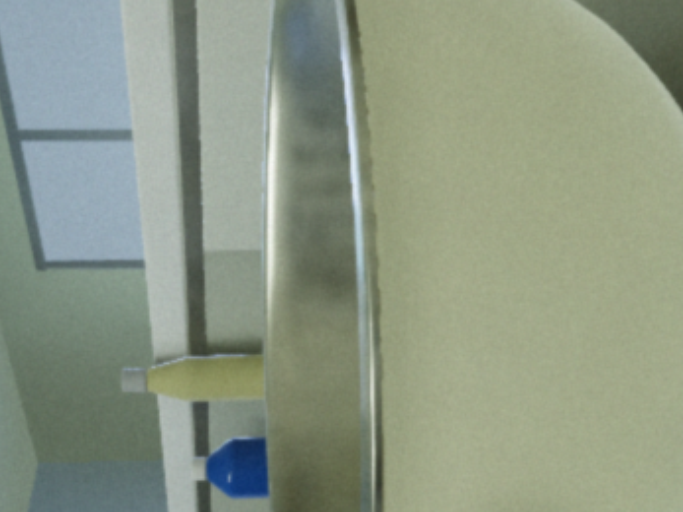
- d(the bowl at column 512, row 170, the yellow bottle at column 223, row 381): 695 millimetres
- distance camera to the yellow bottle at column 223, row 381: 765 millimetres
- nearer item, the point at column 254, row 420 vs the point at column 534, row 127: the point at column 534, row 127
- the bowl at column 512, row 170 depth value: 101 millimetres
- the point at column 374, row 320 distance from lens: 79 millimetres
